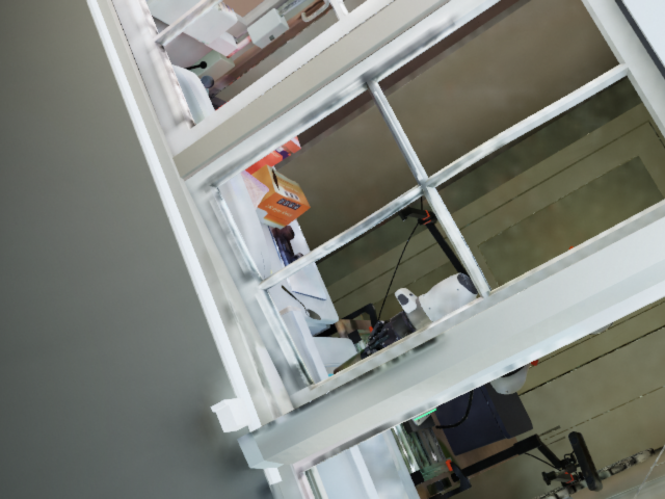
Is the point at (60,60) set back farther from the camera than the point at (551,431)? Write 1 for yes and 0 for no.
0
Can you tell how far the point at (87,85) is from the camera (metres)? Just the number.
1.90
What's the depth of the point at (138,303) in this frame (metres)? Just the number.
1.76
